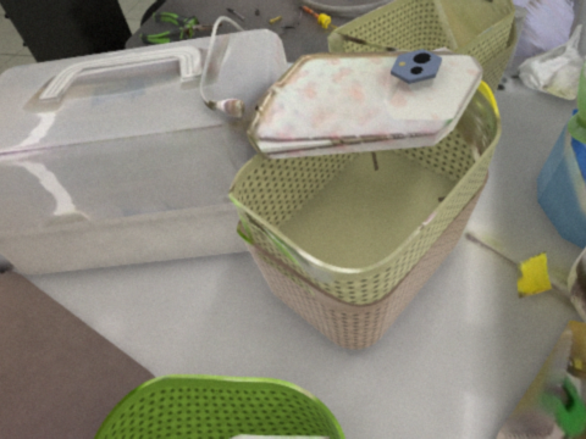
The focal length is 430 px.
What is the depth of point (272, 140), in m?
0.25
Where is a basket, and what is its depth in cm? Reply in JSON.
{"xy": [366, 321], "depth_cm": 25.0}
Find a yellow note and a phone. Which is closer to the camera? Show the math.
Yellow note: pixel (535, 272), depth ≈ 32.2 cm
Phone: pixel (300, 106), depth ≈ 25.8 cm
Compare the depths: 25.8 < 32.2
Closer to the camera: phone
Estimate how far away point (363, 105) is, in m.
0.25
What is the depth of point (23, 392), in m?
0.30
